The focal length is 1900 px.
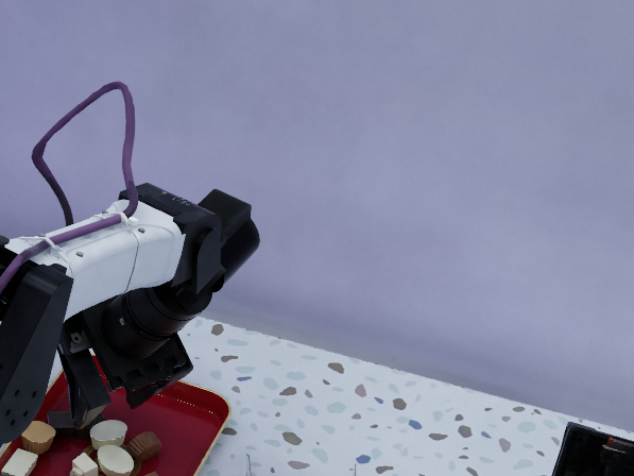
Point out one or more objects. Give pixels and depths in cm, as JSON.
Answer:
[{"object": "cream cube chocolate", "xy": [83, 471], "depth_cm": 168.6}, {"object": "brown chocolate", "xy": [141, 448], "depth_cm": 172.6}, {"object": "white oval chocolate", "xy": [108, 437], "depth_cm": 173.2}]

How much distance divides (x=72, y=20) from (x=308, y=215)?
0.982 feet

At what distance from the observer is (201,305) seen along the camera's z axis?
1.580m

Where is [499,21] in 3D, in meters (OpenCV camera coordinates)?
(0.167, -0.198, 1.742)

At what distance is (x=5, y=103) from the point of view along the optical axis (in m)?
1.905

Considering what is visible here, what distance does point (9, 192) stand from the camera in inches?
77.12

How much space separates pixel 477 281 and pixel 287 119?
249 millimetres

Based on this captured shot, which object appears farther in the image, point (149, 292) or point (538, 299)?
point (538, 299)

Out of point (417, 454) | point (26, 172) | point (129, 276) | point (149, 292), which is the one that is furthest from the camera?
point (26, 172)

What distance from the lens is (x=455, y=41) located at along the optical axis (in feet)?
5.780

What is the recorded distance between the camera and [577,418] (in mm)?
1906

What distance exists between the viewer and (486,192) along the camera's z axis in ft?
6.017

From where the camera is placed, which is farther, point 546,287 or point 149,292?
point 546,287

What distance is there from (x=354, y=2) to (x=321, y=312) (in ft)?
1.142

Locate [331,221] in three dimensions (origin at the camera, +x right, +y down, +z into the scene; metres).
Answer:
(0.015, -0.016, 1.889)

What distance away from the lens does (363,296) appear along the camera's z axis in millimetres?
1926

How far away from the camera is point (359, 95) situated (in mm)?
1812

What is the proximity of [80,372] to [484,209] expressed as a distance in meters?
0.442
